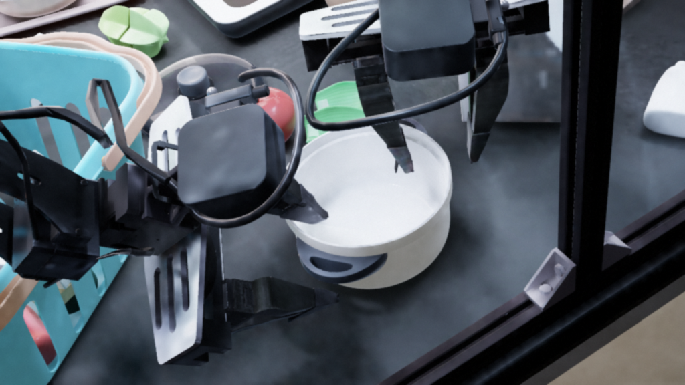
**Question:** Does pixel (531, 318) lie beyond 1000 mm of the camera?
**Answer:** no

**Question:** Compute the depth of the light green toy vegetable seen at (150, 40) in camera coordinates.
**Answer:** The depth is 803 mm.

**Question:** What's the camera depth reading for pixel (613, 184)?
**Answer:** Close to 636 mm.

**Question:** What's nearer the camera in this picture, pixel (655, 311) or pixel (275, 181)?
**Answer:** Pixel (275, 181) is nearer the lens.

